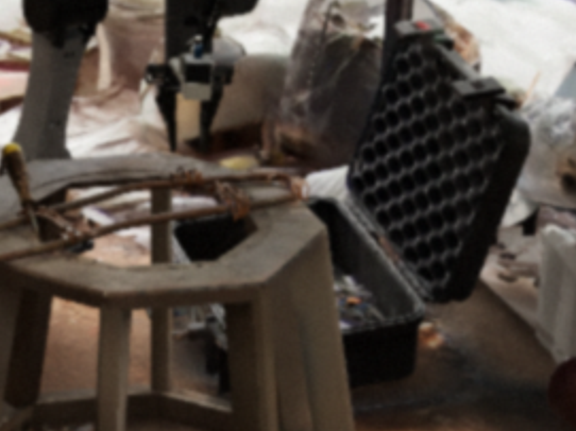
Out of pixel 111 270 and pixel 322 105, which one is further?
pixel 322 105

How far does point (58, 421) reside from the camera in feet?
9.418

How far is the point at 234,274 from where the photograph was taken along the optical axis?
2.448 meters

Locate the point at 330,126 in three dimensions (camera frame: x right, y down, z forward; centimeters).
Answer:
(6.4, -13.4, 347.2)

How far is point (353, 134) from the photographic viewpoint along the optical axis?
3.476 m

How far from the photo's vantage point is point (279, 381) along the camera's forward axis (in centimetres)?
280.3

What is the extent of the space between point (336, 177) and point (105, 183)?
64.5 centimetres

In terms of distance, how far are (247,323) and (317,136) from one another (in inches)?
41.33

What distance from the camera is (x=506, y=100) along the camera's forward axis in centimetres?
292.6

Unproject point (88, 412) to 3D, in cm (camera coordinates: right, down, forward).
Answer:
(-24.9, 24.6, 287.9)

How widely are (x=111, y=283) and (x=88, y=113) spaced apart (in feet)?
4.099

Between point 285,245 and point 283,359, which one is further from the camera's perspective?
point 283,359

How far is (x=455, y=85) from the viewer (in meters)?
2.928

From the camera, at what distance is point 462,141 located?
3001mm

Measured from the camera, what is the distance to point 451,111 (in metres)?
3.028

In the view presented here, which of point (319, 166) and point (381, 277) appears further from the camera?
point (319, 166)

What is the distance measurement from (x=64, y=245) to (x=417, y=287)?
2.242 feet
